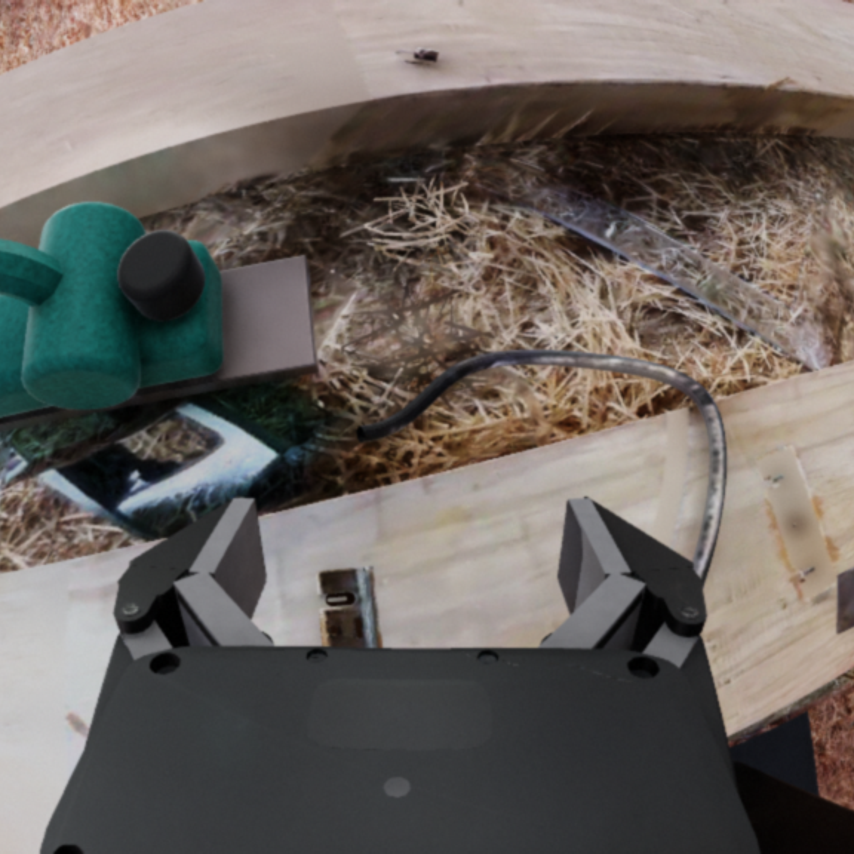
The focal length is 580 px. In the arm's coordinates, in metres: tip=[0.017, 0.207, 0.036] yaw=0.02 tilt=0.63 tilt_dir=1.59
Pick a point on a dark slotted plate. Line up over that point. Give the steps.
Dark slotted plate: pixel (359, 630)
Where the gripper would land: (414, 546)
Error right in the image ≈ -0.024 m
Error up in the image ≈ -0.039 m
Image right, in the arm's axes = (cos(yaw), sin(yaw)) = (cos(0.02), sin(0.02)) = (1.000, 0.020)
Image up, in the arm's axes = (-sin(yaw), cos(yaw)) = (-0.020, 1.000)
Move = error right × image right + error up × image up = -0.024 × (1.000, 0.020) + (-0.039) × (-0.020, 1.000) = (-0.023, -0.039) m
Goal = tip + move = (0.017, 0.207) + (-0.023, -0.039) = (-0.006, 0.168) m
Length of the move = √((-0.023)² + (-0.039)²) = 0.045 m
Lined up to begin with (within 0.02 m)? 0.045 ≥ 0.02, so no
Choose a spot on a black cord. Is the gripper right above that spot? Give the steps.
Black cord: pixel (610, 362)
Where the gripper would land: (414, 546)
Error right in the image ≈ 0.108 m
Error up in the image ≈ 0.100 m
Image right, in the arm's axes = (cos(yaw), sin(yaw)) = (cos(0.02), sin(0.02)) = (1.000, 0.020)
Image up, in the arm's axes = (-sin(yaw), cos(yaw)) = (-0.020, 1.000)
Move = error right × image right + error up × image up = 0.108 × (1.000, 0.020) + 0.100 × (-0.020, 1.000) = (0.106, 0.102) m
Goal = tip + move = (0.017, 0.207) + (0.106, 0.102) = (0.123, 0.309) m
Length of the move = √(0.106² + 0.102²) = 0.147 m
Lined up (within 0.02 m)? 0.147 ≥ 0.02, so no
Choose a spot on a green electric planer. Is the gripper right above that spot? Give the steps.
Green electric planer: pixel (169, 318)
Where the gripper would land: (414, 546)
Error right in the image ≈ -0.133 m
Error up in the image ≈ 0.117 m
Image right, in the arm's axes = (cos(yaw), sin(yaw)) = (cos(0.02), sin(0.02)) = (1.000, 0.020)
Image up, in the arm's axes = (-sin(yaw), cos(yaw)) = (-0.020, 1.000)
Move = error right × image right + error up × image up = -0.133 × (1.000, 0.020) + 0.117 × (-0.020, 1.000) = (-0.135, 0.114) m
Goal = tip + move = (0.017, 0.207) + (-0.135, 0.114) = (-0.118, 0.321) m
Length of the move = √((-0.135)² + 0.114²) = 0.177 m
Lined up (within 0.02 m)? 0.177 ≥ 0.02, so no
